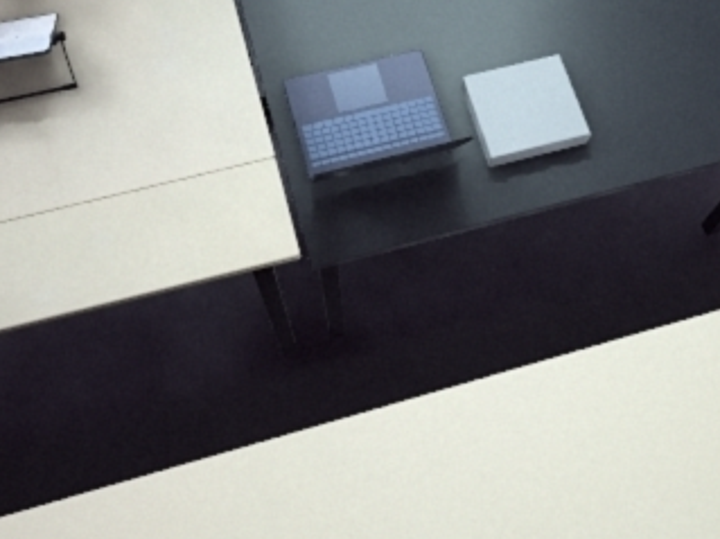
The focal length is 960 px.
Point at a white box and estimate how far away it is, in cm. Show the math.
Pixel: (540, 116)
Edge pixels: (474, 122), (575, 97)
Size in the image = √((575 - 474)² + (122 - 97)²) = 104 px
True size ≈ 22.4 cm
Distance from the camera = focal length × true size / size in the image = 960 × 22.4 / 104 = 206.8 cm
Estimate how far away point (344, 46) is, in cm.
210.0
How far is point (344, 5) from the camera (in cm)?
213.8
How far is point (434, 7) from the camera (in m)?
2.15
